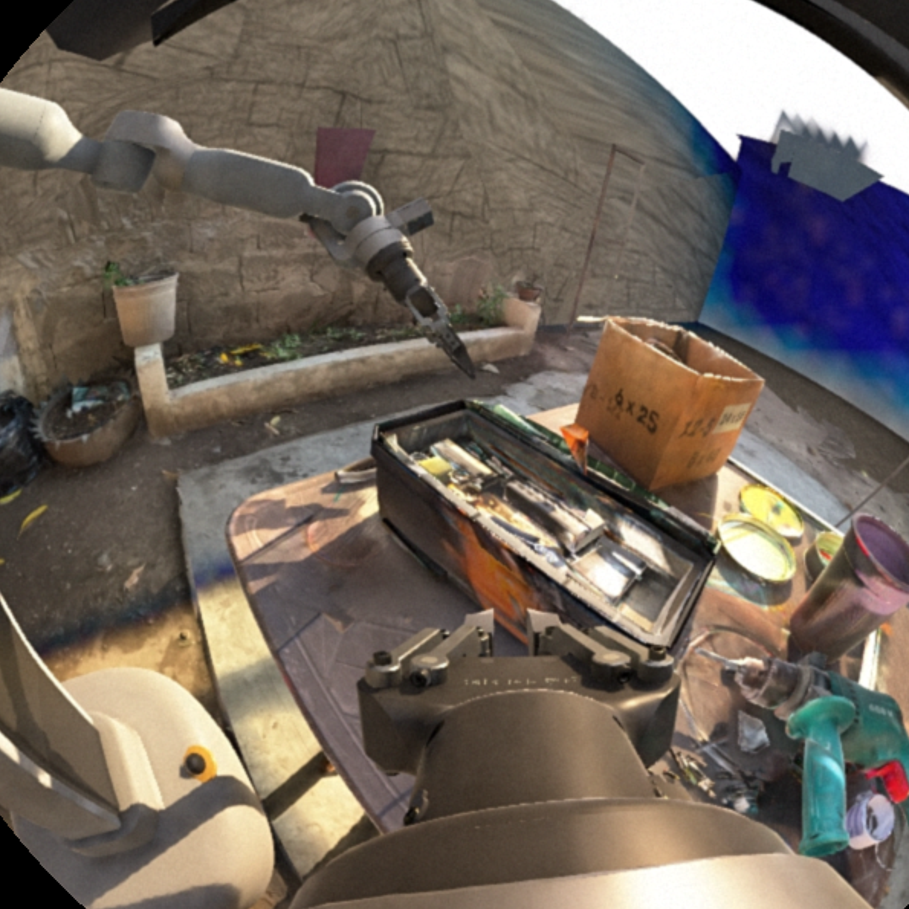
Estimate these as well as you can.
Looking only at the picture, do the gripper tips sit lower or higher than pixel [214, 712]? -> higher
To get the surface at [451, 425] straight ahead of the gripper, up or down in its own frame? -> up
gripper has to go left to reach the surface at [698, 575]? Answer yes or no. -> no
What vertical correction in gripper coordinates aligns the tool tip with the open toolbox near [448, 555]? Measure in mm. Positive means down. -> -10
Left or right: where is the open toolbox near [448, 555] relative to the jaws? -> left
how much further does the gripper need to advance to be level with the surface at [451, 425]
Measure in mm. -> 225
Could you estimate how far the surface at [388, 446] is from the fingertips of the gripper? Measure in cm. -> 22.0
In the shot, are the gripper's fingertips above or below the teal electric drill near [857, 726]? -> above
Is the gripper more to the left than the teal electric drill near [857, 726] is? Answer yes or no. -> yes
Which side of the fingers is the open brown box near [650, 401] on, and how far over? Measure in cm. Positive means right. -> 19.9
